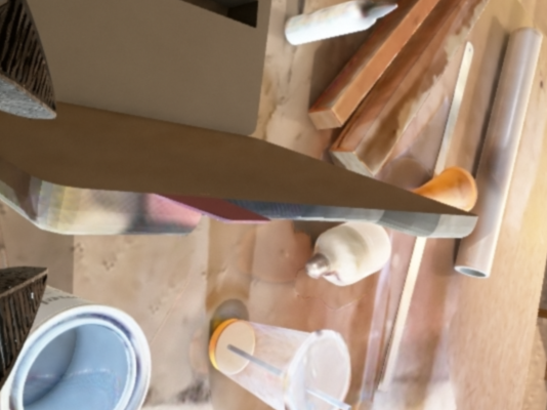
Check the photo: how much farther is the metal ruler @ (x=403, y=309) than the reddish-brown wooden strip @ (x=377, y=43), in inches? Approx. 5.7 in.
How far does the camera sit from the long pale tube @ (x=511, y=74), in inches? Approx. 43.2 in.
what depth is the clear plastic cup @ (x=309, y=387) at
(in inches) Approx. 21.0 in.
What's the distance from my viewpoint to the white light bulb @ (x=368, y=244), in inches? Approx. 28.2 in.
